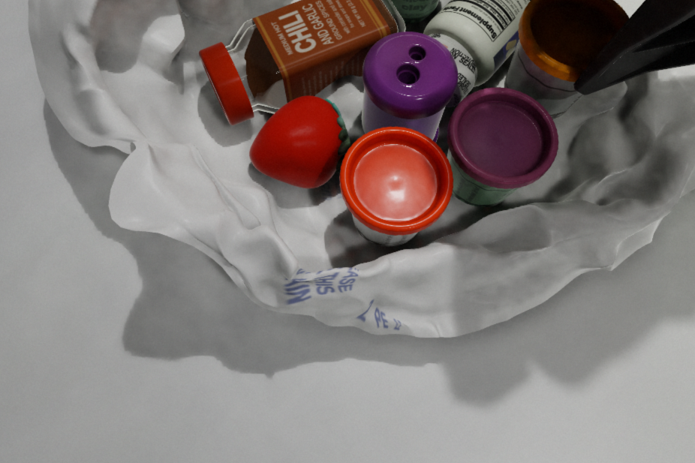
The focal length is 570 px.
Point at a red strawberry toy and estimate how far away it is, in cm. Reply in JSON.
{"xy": [298, 139], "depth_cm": 27.4}
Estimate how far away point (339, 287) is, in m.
0.234
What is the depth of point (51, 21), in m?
0.267
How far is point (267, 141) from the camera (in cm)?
27.7
